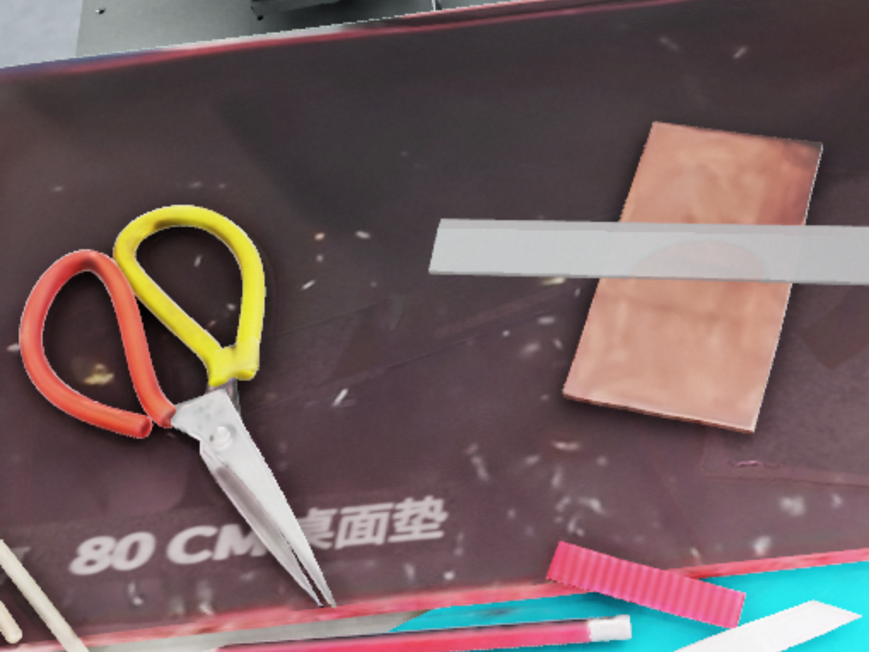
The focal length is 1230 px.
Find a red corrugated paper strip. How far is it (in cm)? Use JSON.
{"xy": [690, 596], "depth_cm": 40.9}
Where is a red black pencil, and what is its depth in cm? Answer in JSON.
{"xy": [612, 627], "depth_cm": 40.5}
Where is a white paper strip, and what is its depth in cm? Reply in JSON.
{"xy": [796, 622], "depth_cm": 40.1}
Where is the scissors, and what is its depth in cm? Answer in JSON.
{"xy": [236, 449], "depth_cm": 46.0}
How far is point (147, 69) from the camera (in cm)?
59.6
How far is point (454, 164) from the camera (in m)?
0.537
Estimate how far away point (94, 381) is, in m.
0.496
